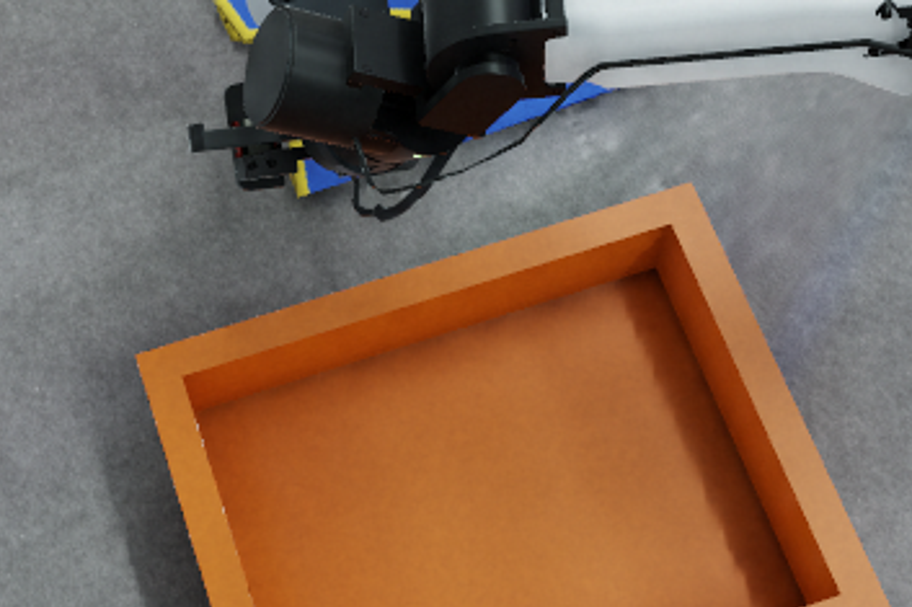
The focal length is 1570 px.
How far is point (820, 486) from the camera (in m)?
0.864
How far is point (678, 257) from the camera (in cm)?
93.2
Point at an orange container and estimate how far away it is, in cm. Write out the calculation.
Location: (618, 515)
Edges: (206, 592), (792, 397)
Apparent span = √((792 − 206)² + (592 − 397)²) = 618 px
Physical span ≈ 34.6 cm
Depth = focal length × physical span ÷ apparent span = 1570 × 34.6 ÷ 618 = 87.9 cm
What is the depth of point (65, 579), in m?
0.929
